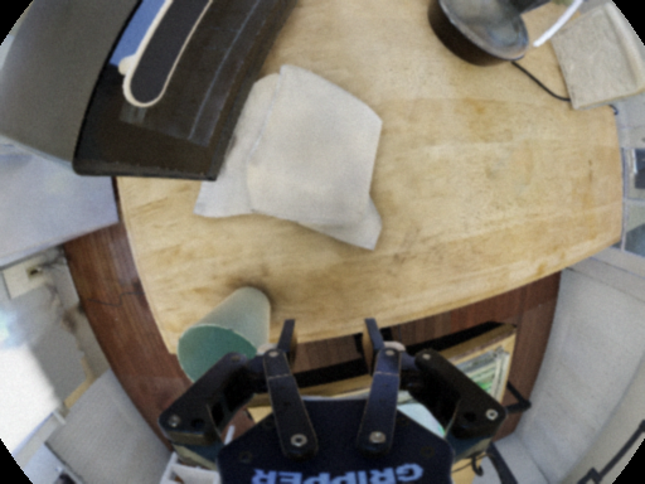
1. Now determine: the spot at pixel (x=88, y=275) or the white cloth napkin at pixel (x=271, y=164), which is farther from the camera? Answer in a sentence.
Between the spot at pixel (x=88, y=275) and the white cloth napkin at pixel (x=271, y=164), the more distant from the lens is the spot at pixel (x=88, y=275).
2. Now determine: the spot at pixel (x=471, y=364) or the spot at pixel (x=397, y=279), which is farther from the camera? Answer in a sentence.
Between the spot at pixel (x=471, y=364) and the spot at pixel (x=397, y=279), the more distant from the lens is the spot at pixel (x=471, y=364).
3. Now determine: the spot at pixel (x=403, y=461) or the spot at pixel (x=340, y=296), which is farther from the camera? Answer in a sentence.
Between the spot at pixel (x=403, y=461) and the spot at pixel (x=340, y=296), the more distant from the lens is the spot at pixel (x=340, y=296).
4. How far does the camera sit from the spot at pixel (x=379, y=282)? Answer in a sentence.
Relative to the camera, the spot at pixel (x=379, y=282) sits at a depth of 329 millimetres.
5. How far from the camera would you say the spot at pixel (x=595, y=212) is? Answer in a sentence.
The camera's distance to the spot at pixel (x=595, y=212) comes out to 321 millimetres.
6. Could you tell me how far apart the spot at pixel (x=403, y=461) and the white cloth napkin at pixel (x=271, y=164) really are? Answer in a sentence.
Measured point to point, the spot at pixel (x=403, y=461) and the white cloth napkin at pixel (x=271, y=164) are 270 millimetres apart.
